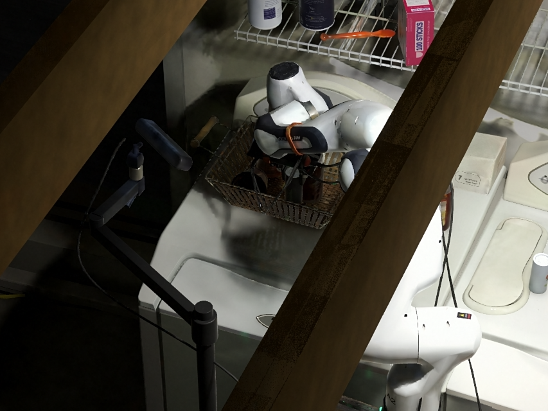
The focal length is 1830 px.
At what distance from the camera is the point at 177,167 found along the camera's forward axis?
363.8 centimetres

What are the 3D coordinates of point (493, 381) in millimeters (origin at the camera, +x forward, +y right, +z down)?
(3962, 473, 381)

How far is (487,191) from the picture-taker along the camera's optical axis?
14.234 feet

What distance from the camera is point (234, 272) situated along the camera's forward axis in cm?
417.0

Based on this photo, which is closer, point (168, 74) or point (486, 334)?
point (486, 334)

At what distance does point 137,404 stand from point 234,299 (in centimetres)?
103.4

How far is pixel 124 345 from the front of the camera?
525.5 cm

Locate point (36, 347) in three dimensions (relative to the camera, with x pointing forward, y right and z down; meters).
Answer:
(5.252, -0.679, 0.407)

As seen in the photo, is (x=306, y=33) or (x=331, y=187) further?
(x=306, y=33)

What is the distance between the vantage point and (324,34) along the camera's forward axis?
4.28 metres

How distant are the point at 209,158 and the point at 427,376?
5.249 feet

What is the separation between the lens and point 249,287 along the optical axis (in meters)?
4.15

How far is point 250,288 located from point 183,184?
1.06 meters

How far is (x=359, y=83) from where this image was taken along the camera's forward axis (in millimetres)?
4430

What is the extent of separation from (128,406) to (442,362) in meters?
1.71

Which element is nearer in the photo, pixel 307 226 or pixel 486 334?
pixel 486 334

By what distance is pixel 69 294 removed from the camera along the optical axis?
5.36 metres
